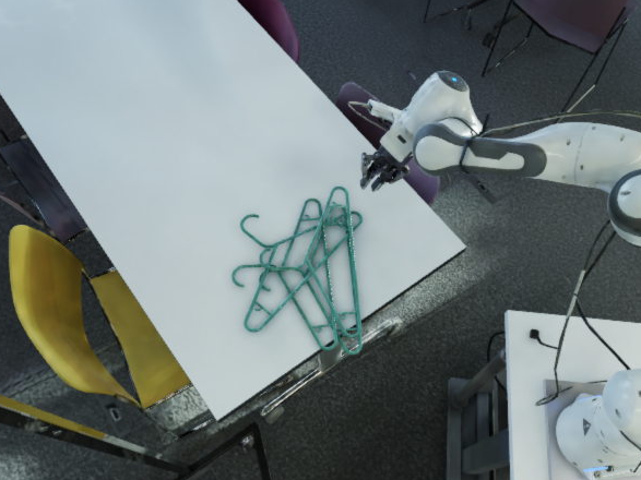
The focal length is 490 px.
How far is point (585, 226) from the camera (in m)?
2.298
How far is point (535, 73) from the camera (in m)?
2.696
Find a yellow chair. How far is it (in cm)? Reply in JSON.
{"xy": [31, 259], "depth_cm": 118.5}
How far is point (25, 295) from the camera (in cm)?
113.9
